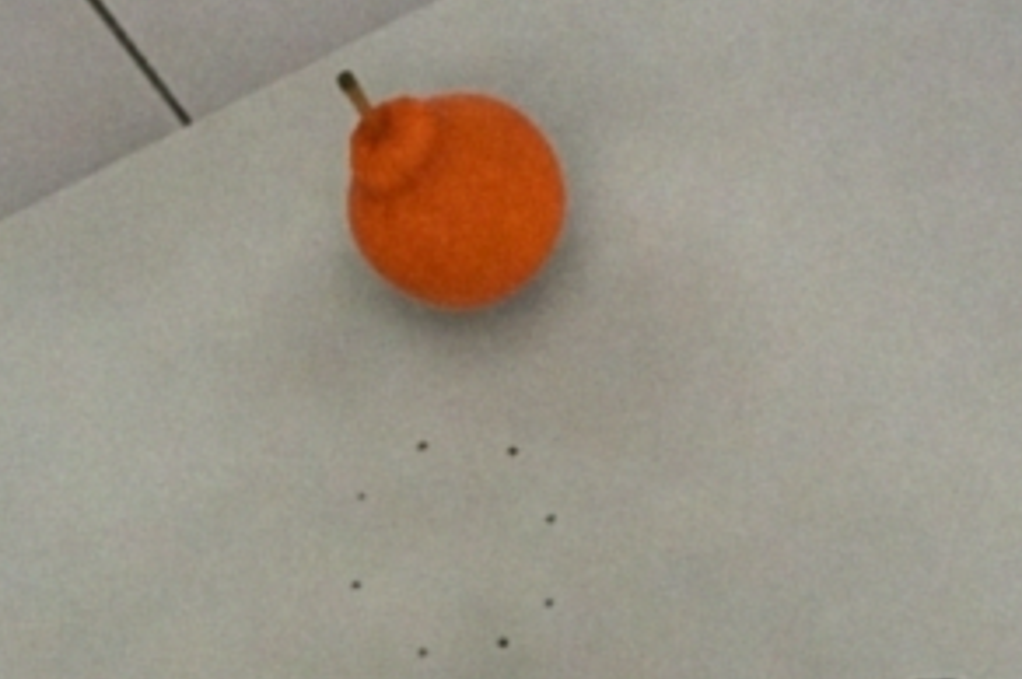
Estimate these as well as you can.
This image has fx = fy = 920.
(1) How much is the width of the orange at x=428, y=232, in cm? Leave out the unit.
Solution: 8.0
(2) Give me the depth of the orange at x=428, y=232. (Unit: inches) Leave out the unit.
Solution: 12.4
